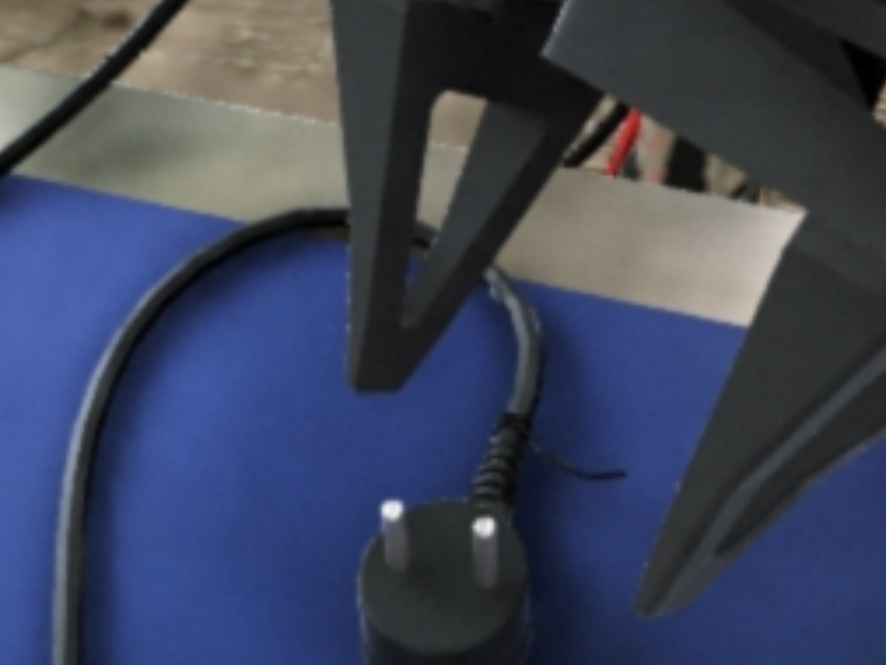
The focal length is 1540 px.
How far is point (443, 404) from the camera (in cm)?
34.2
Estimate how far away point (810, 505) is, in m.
0.319
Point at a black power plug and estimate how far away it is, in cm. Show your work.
Position in the image: (425, 572)
Edge pixels: (357, 586), (527, 578)
Size in pixels = sqrt((527 - 357)**2 + (586 - 578)**2) = 170 px
Real size ~ 3.0 cm
Depth = focal length * real size / size in pixels = 1540 * 3.0 / 170 = 27.2 cm
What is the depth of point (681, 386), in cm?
34.1
